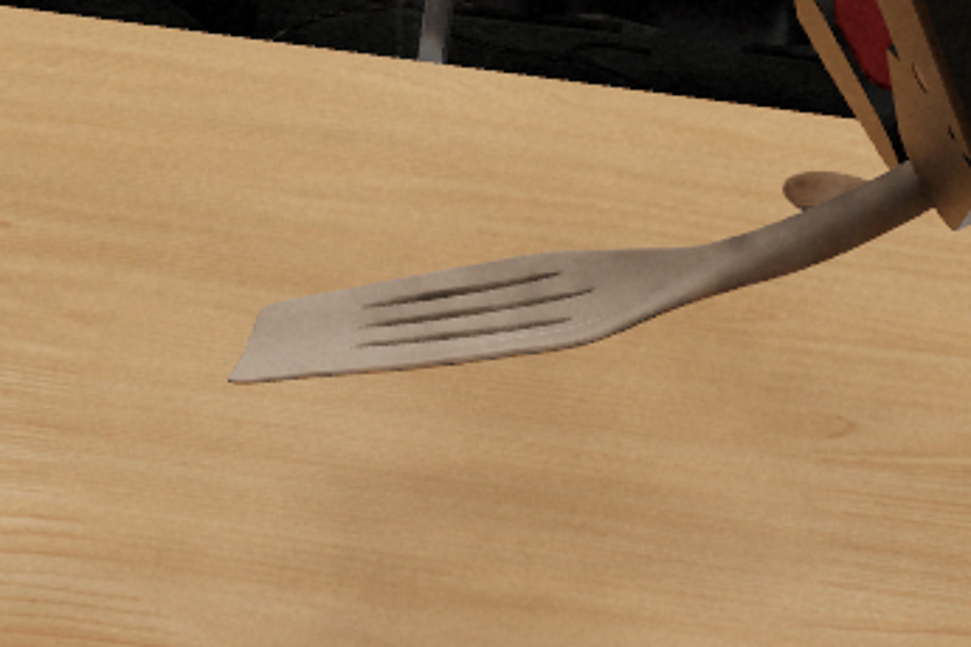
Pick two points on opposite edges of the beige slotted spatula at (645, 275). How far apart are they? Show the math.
Real size ~ 15.3 cm
Edges: (233, 368), (925, 213)
Apparent size = sqrt((925 - 233)**2 + (368 - 213)**2) = 709 px
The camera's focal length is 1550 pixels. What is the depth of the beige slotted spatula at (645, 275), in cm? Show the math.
Distance from the camera = focal length * real size / apparent size = 1550 * 15.3 / 709 = 33.4 cm
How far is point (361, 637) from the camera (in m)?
0.399
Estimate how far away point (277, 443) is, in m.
0.462
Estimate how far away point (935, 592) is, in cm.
43.6
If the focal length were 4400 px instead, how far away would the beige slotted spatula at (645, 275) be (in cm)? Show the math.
Distance from the camera = focal length * real size / apparent size = 4400 * 15.3 / 709 = 95.0 cm
